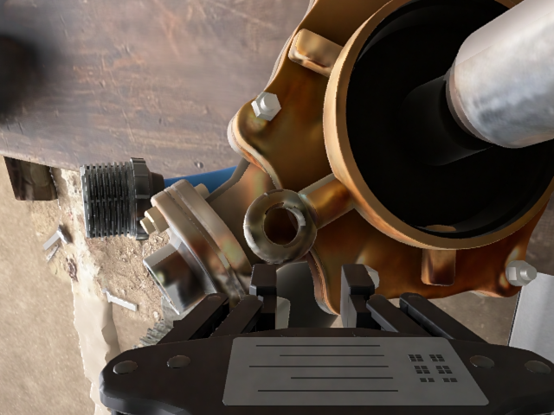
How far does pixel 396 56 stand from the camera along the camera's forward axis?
0.27 metres

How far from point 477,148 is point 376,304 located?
13.5 centimetres

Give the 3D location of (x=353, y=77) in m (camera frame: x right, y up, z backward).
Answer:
(0.039, 0.067, -0.257)

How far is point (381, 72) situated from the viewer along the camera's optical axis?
263 mm

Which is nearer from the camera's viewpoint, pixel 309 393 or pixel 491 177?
pixel 309 393

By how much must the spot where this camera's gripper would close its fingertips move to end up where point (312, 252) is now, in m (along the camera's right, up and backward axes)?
(0.007, 0.005, -0.084)

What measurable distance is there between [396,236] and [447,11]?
5.03 inches

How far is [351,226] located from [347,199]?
0.03 meters

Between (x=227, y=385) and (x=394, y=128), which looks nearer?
(x=227, y=385)

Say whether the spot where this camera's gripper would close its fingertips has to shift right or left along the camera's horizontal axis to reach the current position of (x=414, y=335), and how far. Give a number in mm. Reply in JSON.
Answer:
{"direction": "right", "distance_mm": 19}

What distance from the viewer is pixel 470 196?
0.28 metres

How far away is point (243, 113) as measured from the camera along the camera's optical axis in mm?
240

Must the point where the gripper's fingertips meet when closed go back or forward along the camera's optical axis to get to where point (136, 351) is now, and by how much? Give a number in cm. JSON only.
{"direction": "back", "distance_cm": 6.4}

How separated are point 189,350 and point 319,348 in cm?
2.7

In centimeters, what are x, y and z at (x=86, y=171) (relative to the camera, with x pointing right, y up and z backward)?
(-14.0, 2.6, -36.8)

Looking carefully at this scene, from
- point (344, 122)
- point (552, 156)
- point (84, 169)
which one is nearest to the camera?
point (344, 122)

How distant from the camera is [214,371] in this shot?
96 mm

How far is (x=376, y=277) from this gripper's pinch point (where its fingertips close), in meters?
0.08

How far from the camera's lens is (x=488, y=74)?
0.20 metres

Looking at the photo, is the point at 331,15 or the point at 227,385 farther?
the point at 331,15

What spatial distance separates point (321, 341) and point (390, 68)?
0.20 metres

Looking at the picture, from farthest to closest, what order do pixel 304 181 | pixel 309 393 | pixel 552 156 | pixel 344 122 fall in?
1. pixel 552 156
2. pixel 304 181
3. pixel 344 122
4. pixel 309 393

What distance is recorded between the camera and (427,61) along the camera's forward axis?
0.902ft

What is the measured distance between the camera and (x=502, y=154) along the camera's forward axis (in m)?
0.29

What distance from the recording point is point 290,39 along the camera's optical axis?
261mm

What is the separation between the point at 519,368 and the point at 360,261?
15.7cm

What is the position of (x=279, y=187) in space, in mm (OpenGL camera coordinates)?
(1, 10, -246)
